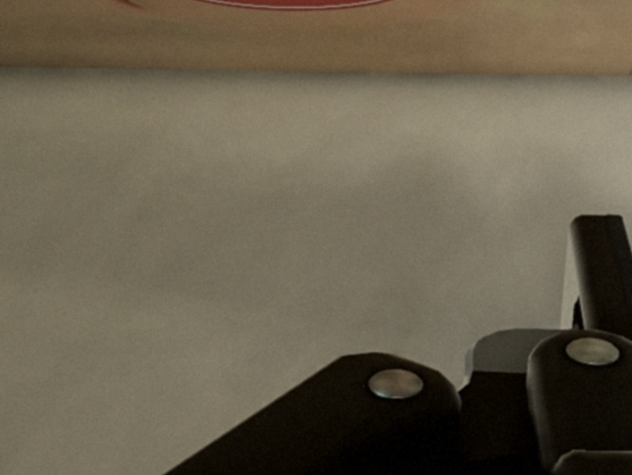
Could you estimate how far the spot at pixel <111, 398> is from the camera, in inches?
9 in
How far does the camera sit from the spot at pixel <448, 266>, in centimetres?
22 cm
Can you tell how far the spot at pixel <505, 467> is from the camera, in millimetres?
116 mm
